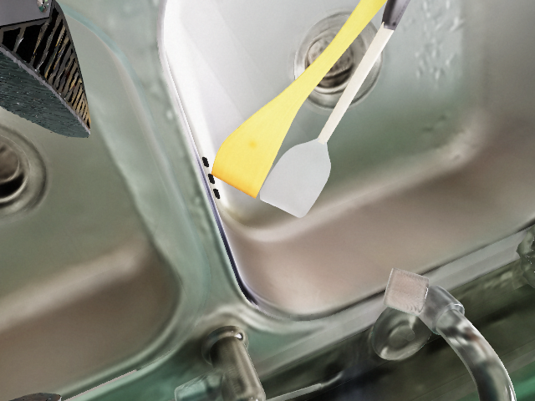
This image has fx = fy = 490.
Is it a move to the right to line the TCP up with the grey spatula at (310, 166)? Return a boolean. true
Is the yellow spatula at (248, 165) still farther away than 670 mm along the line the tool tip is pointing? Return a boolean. false
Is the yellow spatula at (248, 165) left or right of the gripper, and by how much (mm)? right: 18 mm
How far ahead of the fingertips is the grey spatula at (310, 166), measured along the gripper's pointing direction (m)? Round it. 0.38 m
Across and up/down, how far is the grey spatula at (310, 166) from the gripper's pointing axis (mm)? right: 87 mm; up: 123 mm
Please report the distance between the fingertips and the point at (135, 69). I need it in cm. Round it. 17 cm
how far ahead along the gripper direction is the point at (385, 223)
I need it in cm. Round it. 39 cm
